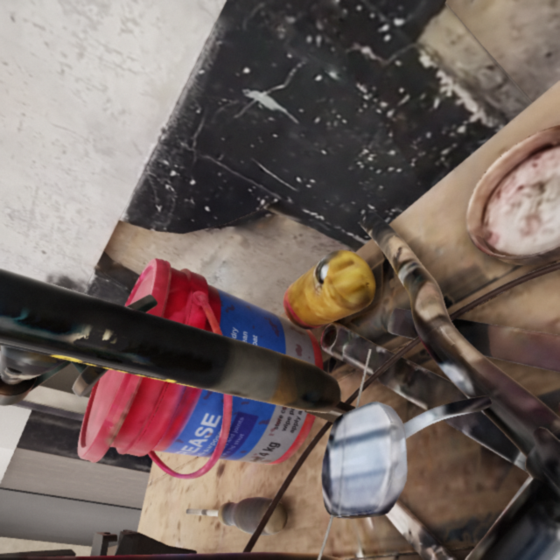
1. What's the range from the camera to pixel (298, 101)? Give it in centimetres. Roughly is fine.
40 centimeters
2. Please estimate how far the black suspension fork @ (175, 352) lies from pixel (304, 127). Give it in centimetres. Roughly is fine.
31 centimeters
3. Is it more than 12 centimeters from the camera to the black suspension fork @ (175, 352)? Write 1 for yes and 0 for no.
1
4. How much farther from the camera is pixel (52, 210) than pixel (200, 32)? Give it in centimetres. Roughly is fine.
17 centimeters
